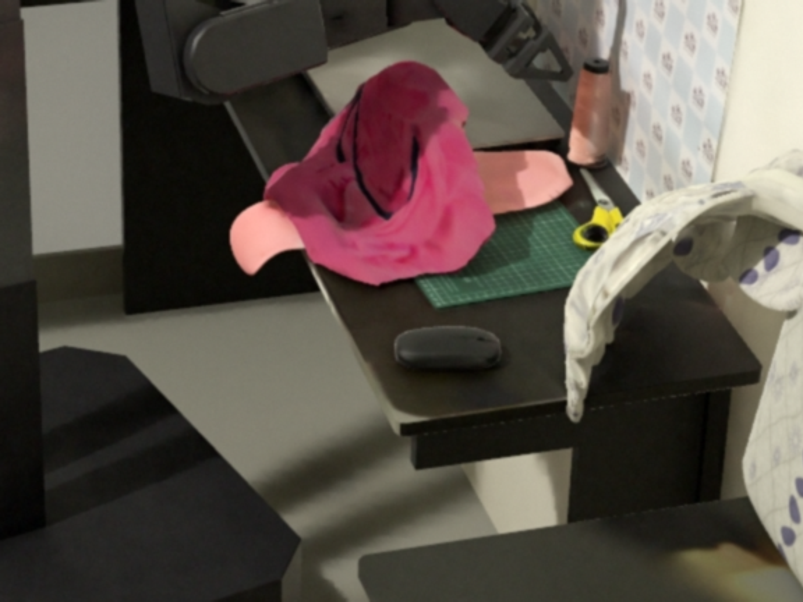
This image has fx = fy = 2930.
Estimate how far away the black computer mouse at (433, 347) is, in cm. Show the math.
True size: about 10.9 cm
Edge pixels: (394, 347), (500, 347)
Apparent size = 500 - 394 = 106 px
Distance from the camera = focal length * true size / apparent size = 2930 * 10.9 / 106 = 301.3 cm
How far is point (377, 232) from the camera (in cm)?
322.2
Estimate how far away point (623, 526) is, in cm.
279.8
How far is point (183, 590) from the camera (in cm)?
349.0
